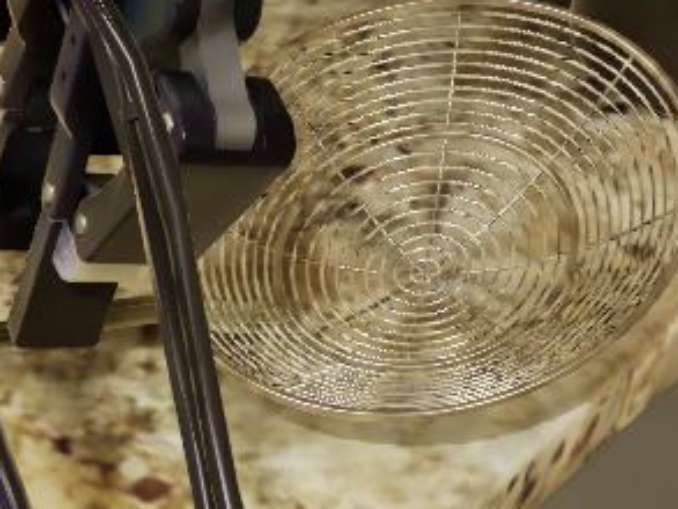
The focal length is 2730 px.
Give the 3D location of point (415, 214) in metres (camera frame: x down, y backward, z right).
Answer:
(-0.011, -0.748, 0.021)

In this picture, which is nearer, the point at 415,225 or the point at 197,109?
the point at 197,109

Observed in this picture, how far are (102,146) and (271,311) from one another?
0.103 metres

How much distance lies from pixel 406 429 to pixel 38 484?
0.094 meters

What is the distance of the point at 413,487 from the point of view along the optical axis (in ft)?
2.196

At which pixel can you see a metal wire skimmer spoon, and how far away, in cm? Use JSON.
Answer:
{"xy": [260, 313], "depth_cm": 70.6}

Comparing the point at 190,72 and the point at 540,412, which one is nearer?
the point at 190,72

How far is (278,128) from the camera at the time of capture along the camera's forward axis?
22.51 inches

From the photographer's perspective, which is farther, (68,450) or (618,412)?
(618,412)

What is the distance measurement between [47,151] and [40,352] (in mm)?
60

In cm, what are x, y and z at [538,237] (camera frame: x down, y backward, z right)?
(-0.5, -74.6, 5.4)

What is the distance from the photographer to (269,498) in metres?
0.661

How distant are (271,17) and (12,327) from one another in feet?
0.639

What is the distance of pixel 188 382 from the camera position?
44.7 centimetres

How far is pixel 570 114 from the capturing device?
79.0cm

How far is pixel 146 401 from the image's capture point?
68.2cm

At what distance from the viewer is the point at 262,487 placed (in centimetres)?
66.4

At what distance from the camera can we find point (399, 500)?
66.5 cm
